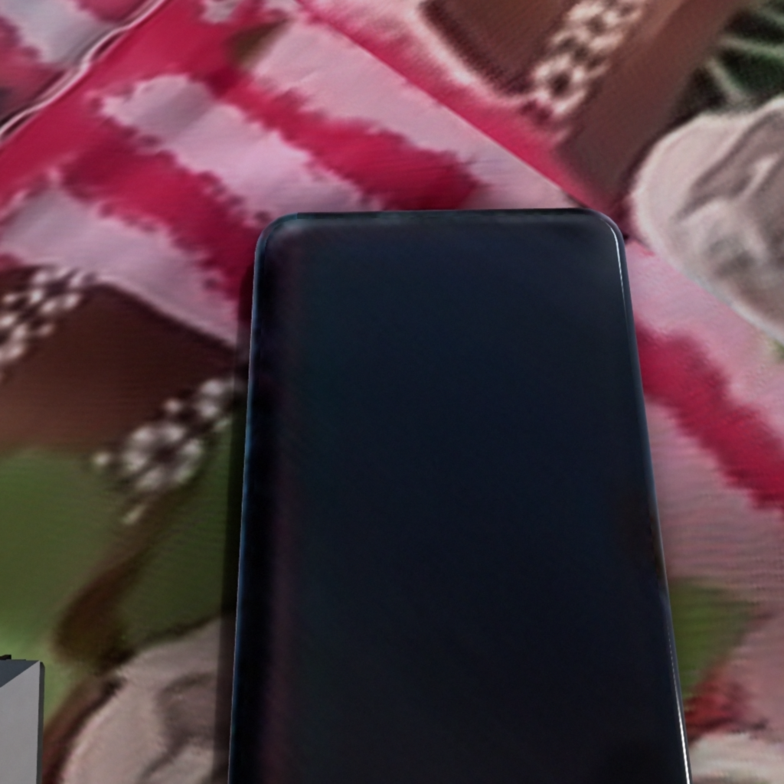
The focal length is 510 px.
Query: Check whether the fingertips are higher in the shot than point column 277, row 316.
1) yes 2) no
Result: 2)
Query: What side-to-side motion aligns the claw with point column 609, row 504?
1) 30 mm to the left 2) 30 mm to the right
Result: 2)
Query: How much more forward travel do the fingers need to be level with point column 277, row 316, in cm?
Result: 2.2 cm.
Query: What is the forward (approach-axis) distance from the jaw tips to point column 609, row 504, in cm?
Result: 1.5 cm.
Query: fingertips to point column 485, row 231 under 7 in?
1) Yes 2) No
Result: 1)
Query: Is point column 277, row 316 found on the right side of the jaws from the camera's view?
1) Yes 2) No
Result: 2)
